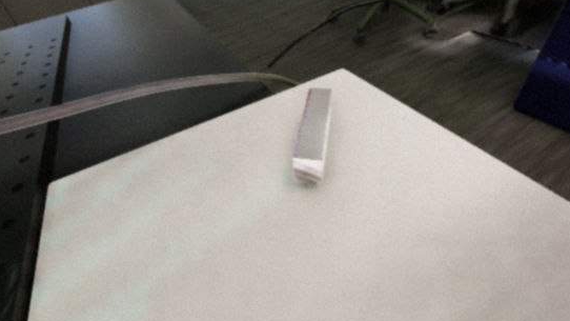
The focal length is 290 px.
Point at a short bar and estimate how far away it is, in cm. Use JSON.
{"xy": [303, 164], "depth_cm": 12.9}
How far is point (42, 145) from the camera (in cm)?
18.4
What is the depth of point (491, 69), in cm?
131.5
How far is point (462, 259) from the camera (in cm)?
10.3
